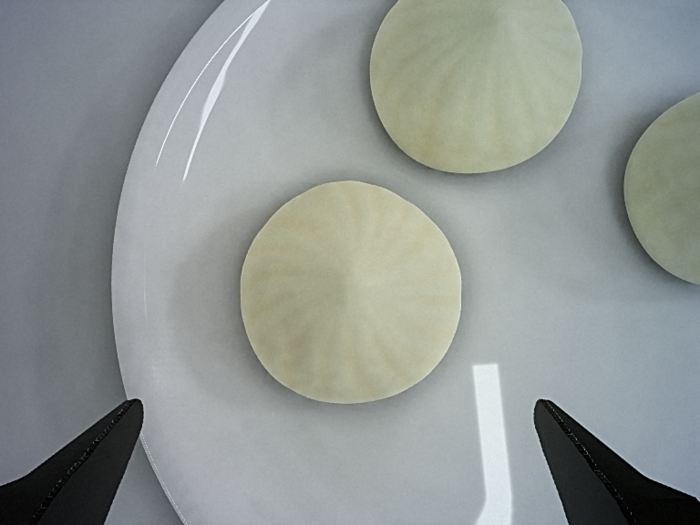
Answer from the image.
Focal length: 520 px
* **fingertip plane to the cream baozi at [341, 268]:** 4.9 centimetres
* **fingertip-to-spot at pixel [285, 5] lateral offset:** left: 2.4 centimetres
* **the spot at pixel [54, 271] side-to-side offset relative to the gripper:** left: 12.2 centimetres
* **the spot at pixel [698, 108] horizontal side vs hand:** right
* **the cream baozi at [341, 268] vert. offset from the gripper's centerline, wrist cam:** up: 0.9 centimetres
* **Hand cam up/down from the tool axis for the spot at pixel [285, 5]:** up
* **the spot at pixel [54, 271] distance along gripper axis:** 9.9 centimetres
